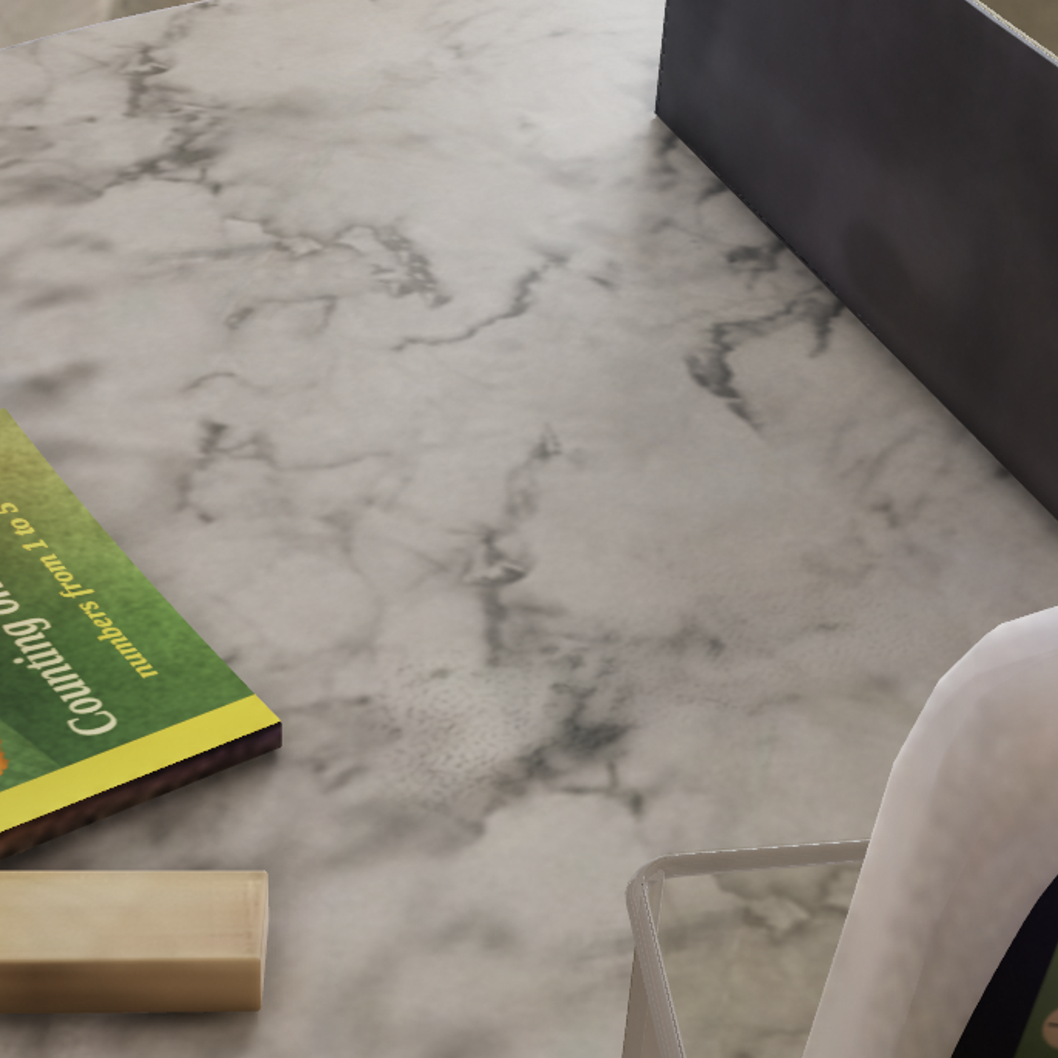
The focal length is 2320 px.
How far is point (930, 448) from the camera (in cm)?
63.9
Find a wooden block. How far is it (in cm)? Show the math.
Position in the image: (215, 923)
Opposite edges: (50, 871), (50, 1013)
Span in pixels = 1013 - 871 = 142 px
Actual span ≈ 2.7 cm
Distance from the camera = focal length × actual span / span in pixels = 2320 × 2.7 / 142 = 44.1 cm
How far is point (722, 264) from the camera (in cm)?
71.2
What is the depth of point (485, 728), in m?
0.518
